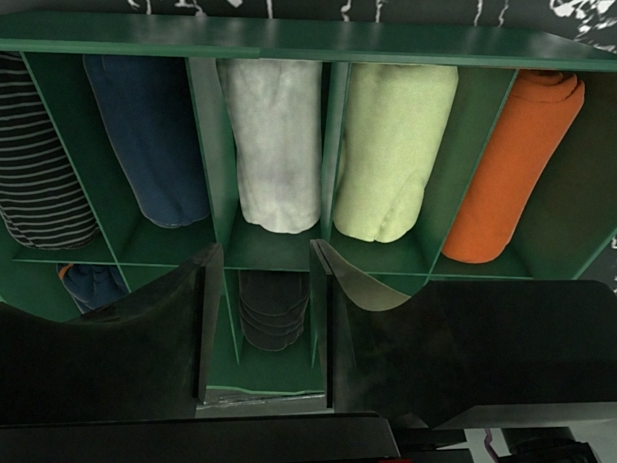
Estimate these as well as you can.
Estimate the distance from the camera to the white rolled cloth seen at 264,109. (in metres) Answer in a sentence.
The distance between the lens and the white rolled cloth seen at 264,109 is 0.151 metres.
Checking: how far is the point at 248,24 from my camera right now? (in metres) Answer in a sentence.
The point at 248,24 appears at a camera distance of 0.153 metres.
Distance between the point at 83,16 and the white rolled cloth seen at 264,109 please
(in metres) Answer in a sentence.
From the point at 83,16 to the white rolled cloth seen at 264,109 it is 0.095 metres.
